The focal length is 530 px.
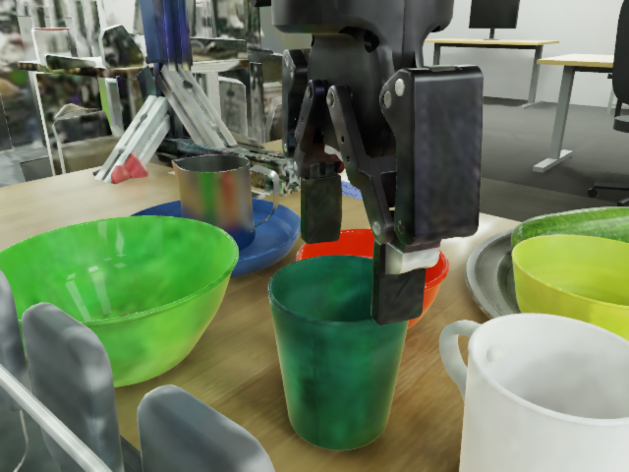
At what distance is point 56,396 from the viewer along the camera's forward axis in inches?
6.11

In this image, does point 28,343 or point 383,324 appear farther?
point 383,324

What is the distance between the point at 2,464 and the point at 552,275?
385mm

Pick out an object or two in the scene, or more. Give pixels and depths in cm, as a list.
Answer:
- gray dish rack (70, 424): 15.4 cm
- silver metal pitcher (207, 186): 46.9 cm
- dark green cup (321, 377): 25.2 cm

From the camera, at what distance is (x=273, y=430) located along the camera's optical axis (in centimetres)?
29.2

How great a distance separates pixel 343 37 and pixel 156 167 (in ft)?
2.146

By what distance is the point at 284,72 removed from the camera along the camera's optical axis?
0.286 m

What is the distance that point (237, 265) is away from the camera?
44.9cm

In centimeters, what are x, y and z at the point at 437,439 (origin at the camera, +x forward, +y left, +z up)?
(28.5, -6.7, -11.0)

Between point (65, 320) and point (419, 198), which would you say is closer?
point (65, 320)

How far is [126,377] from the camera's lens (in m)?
0.312

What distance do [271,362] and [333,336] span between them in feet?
0.404

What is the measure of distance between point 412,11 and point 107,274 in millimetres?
309

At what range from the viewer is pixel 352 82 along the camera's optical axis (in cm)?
21.3

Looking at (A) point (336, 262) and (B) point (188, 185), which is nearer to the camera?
(A) point (336, 262)

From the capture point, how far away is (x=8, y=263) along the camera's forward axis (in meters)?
0.350

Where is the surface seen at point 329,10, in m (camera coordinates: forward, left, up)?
(0.189, -0.005, 0.081)

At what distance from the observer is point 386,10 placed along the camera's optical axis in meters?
0.187
